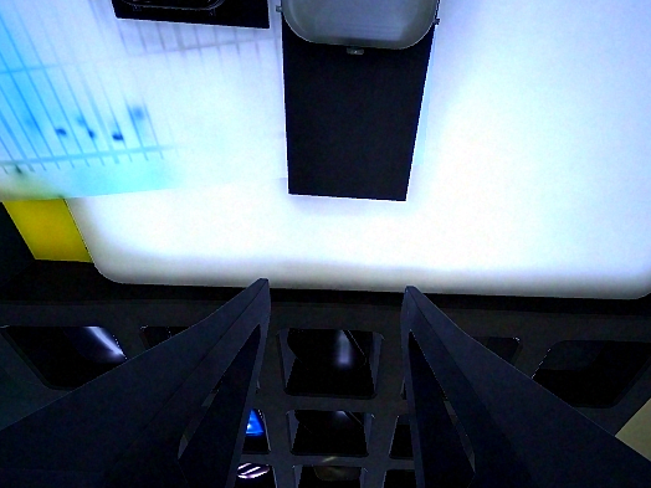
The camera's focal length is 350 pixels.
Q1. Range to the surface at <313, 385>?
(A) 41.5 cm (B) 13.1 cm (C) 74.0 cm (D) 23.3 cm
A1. D

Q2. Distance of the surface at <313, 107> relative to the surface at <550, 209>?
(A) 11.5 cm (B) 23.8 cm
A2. A

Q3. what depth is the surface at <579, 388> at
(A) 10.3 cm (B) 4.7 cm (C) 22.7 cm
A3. C

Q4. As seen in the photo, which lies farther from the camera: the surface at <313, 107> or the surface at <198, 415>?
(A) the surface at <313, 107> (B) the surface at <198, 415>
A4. B

